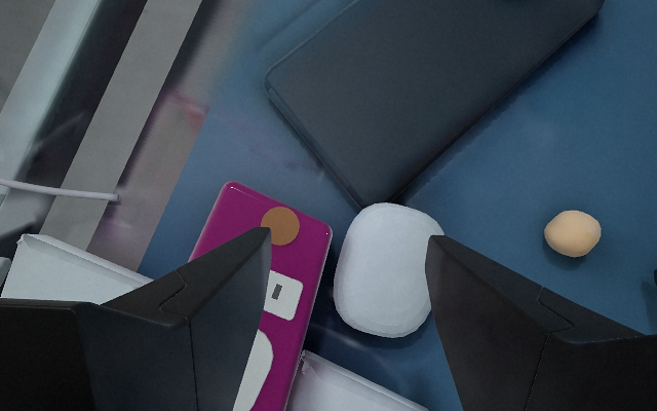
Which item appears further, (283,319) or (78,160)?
(78,160)

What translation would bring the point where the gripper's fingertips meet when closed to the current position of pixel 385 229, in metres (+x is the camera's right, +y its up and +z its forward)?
(0.019, 0.001, 0.073)

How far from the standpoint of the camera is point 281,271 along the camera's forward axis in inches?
6.95

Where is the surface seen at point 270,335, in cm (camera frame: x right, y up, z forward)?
(-2.3, -5.2, 17.4)

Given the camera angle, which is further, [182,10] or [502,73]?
[182,10]

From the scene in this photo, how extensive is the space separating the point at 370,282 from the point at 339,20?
128mm

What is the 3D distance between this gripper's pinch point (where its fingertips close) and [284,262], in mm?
70

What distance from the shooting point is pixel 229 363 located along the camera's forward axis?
0.08 m

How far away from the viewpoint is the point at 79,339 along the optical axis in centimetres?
3.7

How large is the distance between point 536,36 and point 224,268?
8.17 inches

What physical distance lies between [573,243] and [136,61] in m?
1.11

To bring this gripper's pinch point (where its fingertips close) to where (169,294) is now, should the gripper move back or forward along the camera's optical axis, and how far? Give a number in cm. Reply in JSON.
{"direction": "back", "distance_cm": 4.6}

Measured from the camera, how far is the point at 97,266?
187 mm

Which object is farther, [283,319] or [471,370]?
[283,319]

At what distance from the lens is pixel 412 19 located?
0.21 metres

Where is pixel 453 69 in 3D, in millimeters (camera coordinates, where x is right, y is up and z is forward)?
(61, 67, 212)

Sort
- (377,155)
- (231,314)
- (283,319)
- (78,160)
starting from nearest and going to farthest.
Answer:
1. (231,314)
2. (283,319)
3. (377,155)
4. (78,160)

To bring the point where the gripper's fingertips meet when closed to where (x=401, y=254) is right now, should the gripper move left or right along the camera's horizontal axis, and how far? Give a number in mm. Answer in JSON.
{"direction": "right", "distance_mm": 26}

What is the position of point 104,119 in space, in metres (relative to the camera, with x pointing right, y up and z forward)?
(-0.546, 0.209, 1.046)

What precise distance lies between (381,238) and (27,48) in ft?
4.04

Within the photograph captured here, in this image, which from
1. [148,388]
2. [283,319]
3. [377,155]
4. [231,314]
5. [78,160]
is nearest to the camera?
[148,388]

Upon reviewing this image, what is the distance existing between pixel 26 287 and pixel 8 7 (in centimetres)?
123.1

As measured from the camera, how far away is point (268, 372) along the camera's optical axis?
17.1cm

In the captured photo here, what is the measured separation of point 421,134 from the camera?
0.21m

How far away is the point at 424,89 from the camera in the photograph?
0.21 m

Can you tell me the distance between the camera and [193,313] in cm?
6.1

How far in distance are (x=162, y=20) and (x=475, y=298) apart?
119.2 cm
